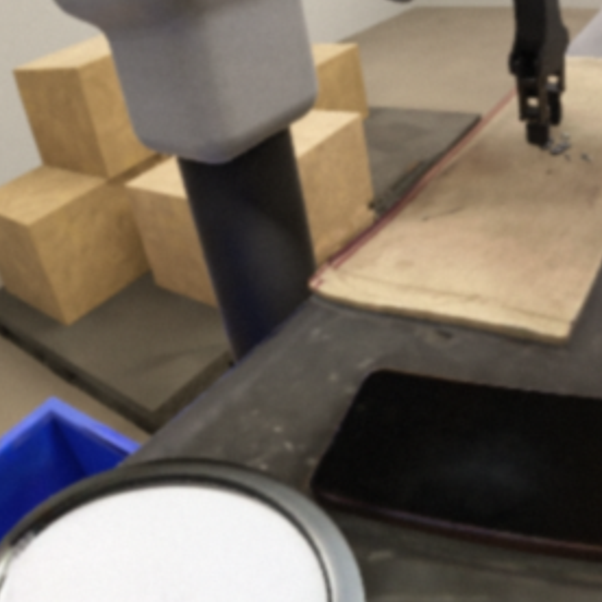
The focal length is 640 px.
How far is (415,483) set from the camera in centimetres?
24.8

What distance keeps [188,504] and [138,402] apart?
4.496 ft

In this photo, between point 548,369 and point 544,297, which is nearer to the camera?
point 548,369

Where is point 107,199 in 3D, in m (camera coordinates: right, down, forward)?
(-0.588, -0.299, 1.855)

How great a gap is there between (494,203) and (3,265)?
191.2 centimetres

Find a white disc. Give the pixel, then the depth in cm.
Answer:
[247,598], 19.3 cm

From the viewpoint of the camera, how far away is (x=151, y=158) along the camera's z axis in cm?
194.7

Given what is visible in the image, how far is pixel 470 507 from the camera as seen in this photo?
233 mm

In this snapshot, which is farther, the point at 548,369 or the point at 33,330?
the point at 33,330

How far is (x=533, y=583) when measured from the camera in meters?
0.209

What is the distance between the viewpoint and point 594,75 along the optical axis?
0.595 meters

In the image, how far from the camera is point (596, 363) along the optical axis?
29.0cm

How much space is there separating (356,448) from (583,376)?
0.374 feet

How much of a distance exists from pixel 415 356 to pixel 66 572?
195 mm

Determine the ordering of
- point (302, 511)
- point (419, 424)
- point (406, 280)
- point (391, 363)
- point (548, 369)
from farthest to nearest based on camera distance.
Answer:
point (406, 280) → point (391, 363) → point (548, 369) → point (419, 424) → point (302, 511)

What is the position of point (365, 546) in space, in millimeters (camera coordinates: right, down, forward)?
(26, 97, 238)

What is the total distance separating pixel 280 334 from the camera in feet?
1.175

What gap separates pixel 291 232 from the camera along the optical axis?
688mm
